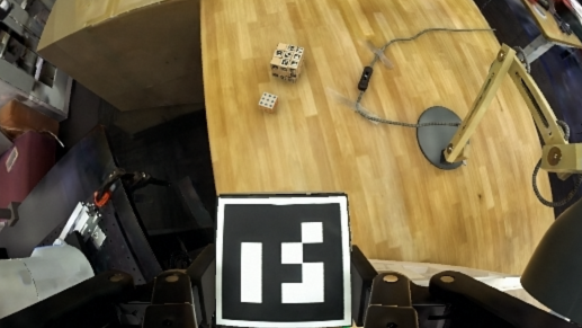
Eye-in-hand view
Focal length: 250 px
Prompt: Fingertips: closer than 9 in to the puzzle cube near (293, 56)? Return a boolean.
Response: false

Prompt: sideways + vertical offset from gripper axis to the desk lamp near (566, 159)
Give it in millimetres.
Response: Go 288 mm right and 52 mm up.

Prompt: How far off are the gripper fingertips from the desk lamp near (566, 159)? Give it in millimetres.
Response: The gap is 294 mm.

